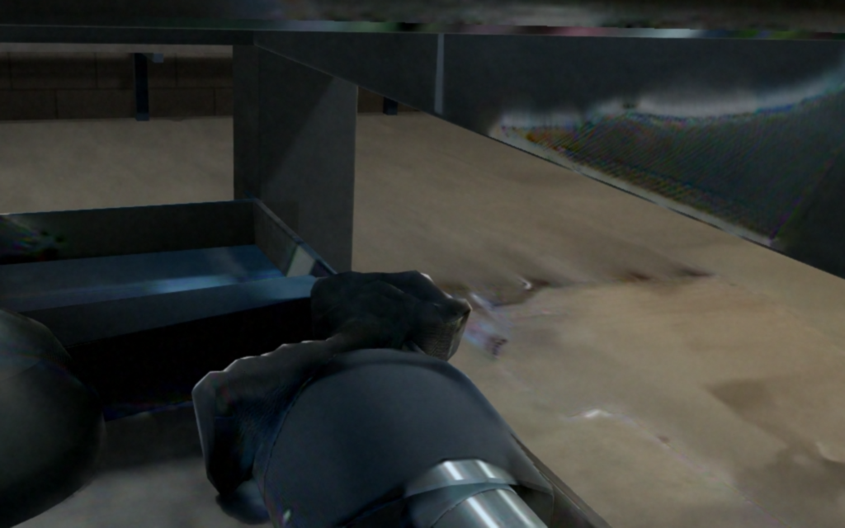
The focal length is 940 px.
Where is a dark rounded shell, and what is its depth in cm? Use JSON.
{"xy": [398, 412], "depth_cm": 46.7}
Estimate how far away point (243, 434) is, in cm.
46.2
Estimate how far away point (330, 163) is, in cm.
90.6
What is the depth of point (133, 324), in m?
0.562
